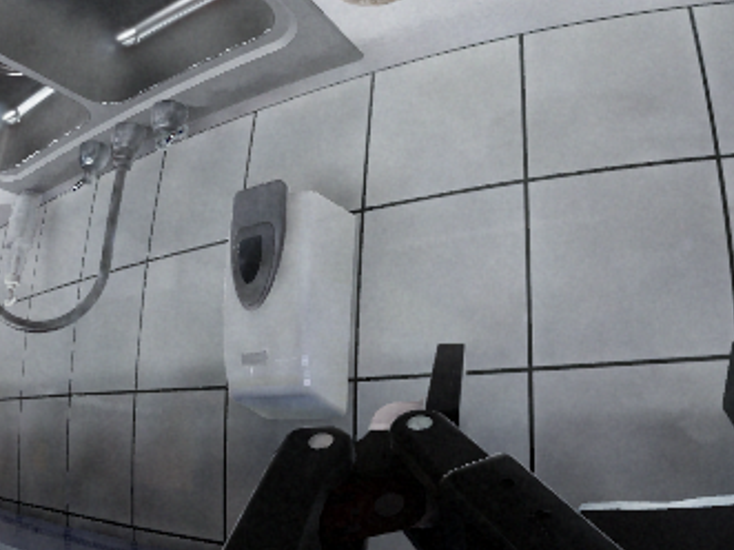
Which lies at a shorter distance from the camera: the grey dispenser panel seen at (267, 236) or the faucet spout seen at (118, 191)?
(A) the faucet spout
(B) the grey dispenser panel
B
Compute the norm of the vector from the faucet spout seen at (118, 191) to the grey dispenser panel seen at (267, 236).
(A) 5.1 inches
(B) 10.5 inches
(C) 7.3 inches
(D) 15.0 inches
D
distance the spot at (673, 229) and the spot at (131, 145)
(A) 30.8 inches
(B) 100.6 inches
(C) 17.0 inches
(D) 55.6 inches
A
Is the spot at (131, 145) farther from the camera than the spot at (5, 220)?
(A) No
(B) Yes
A
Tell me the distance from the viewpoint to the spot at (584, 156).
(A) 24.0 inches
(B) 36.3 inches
A
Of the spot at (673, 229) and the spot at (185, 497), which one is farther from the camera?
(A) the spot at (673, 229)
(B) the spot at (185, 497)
B
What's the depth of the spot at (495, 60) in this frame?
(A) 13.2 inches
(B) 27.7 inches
B
